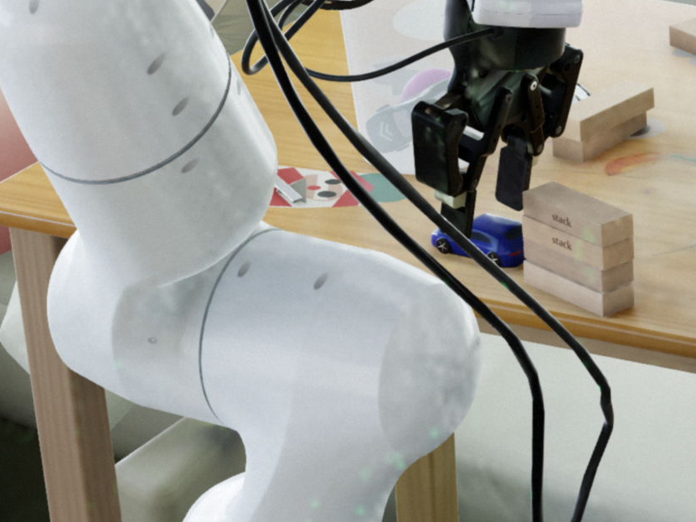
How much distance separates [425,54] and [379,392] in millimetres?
383

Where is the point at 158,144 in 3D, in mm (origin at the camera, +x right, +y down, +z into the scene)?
(-93, -57, 2132)

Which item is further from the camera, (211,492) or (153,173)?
(211,492)

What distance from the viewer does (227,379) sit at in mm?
2269

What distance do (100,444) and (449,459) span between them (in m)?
0.464

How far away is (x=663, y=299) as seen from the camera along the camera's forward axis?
102.94 inches

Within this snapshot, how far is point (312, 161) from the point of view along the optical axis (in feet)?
9.376

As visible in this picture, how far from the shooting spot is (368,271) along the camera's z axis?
2252mm

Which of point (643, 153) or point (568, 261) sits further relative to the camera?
point (643, 153)

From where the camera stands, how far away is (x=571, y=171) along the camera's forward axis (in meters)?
2.812

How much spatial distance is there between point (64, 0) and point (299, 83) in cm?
91.3

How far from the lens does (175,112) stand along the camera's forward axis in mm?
2127

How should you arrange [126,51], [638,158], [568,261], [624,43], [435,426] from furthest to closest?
[624,43]
[638,158]
[568,261]
[435,426]
[126,51]

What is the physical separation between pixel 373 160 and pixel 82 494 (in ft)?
2.756

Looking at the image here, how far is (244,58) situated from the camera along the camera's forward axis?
8.442 feet

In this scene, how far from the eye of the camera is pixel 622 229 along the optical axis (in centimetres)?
258.4

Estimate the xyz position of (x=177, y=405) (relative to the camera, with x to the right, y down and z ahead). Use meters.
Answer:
(-0.091, 0.077, 2.309)

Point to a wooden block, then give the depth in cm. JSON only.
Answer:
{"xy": [605, 230], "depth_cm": 257.6}
